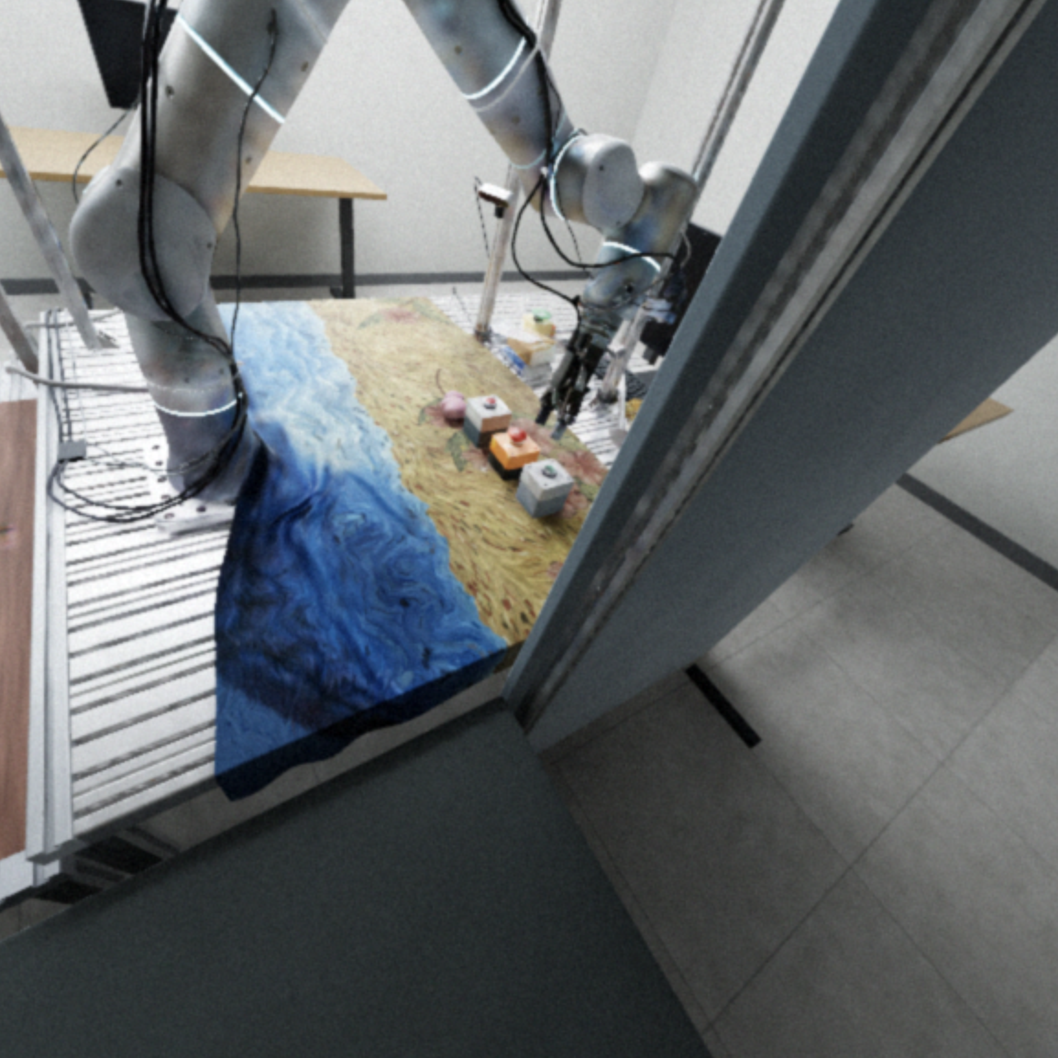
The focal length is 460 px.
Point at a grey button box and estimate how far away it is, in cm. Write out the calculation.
Pixel: (543, 497)
Endpoints: (515, 495), (573, 478)
Size in the image = √((573 − 515)² + (495 − 478)²) = 60 px
True size ≈ 11.6 cm
Depth = focal length × true size / size in the image = 460 × 11.6 / 60 = 88.9 cm
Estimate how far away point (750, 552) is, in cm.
84.3
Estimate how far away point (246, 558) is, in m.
0.720
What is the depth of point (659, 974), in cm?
51.9
